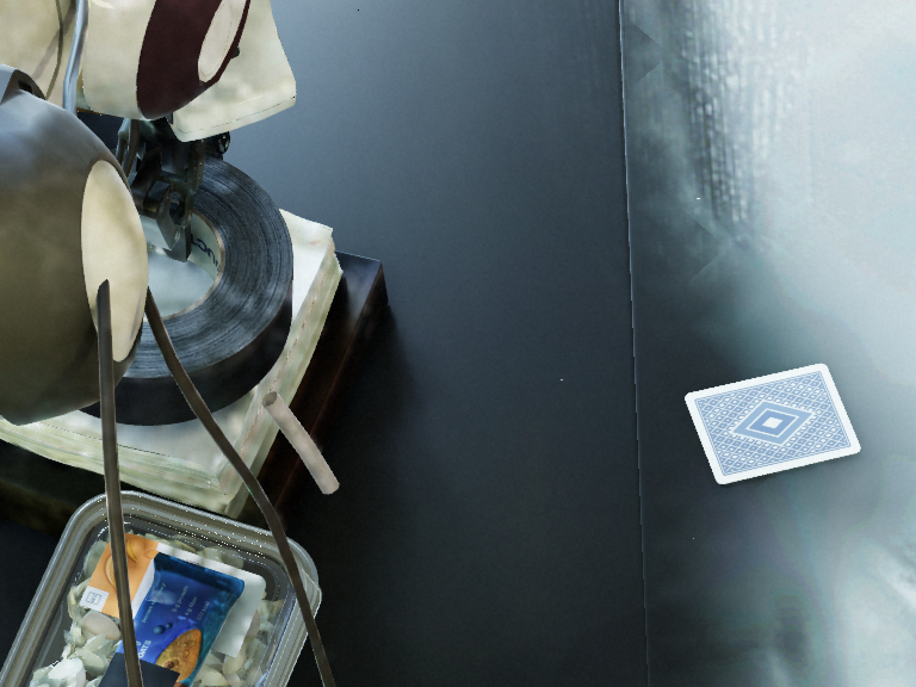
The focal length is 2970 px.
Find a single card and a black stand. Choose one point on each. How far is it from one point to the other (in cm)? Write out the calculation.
Single card: pixel (796, 409), depth ≈ 173.6 cm
Black stand: pixel (361, 302), depth ≈ 171.7 cm
Offset across the image ≈ 26.0 cm
Depth offset = 173.6 - 171.7 = 1.9 cm
Straight-line distance = √(offset across the image² + depth offset²) = √(26.0² + 1.9²) = 26.1 cm
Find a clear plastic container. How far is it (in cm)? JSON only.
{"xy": [17, 644], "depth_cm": 155.3}
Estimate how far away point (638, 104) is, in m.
1.85
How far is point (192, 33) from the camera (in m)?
1.35
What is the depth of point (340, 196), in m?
1.81
